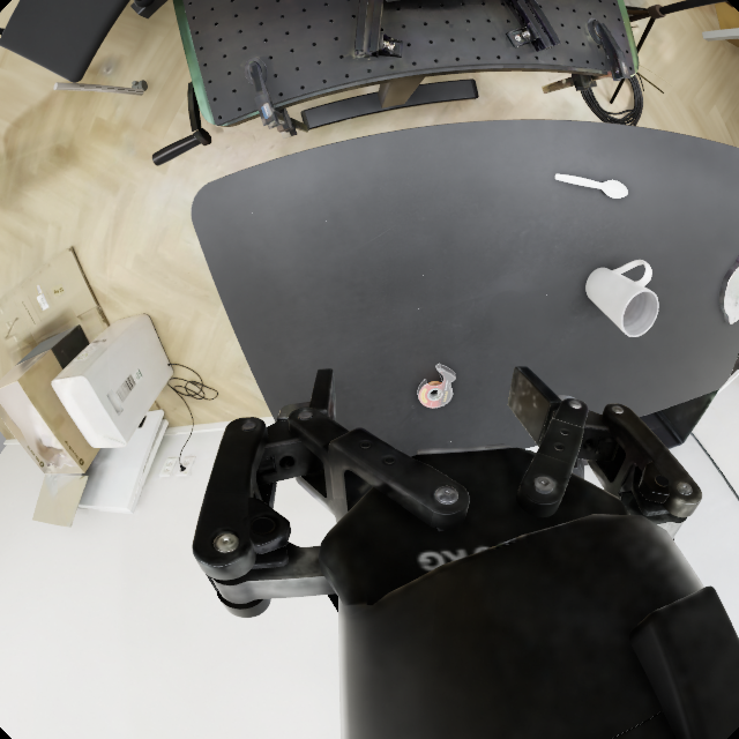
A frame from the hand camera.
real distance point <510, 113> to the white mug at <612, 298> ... 37 in
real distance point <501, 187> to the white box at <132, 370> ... 55 in
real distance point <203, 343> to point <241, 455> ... 60 in
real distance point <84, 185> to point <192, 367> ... 39 in
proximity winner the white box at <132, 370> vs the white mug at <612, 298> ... The white mug
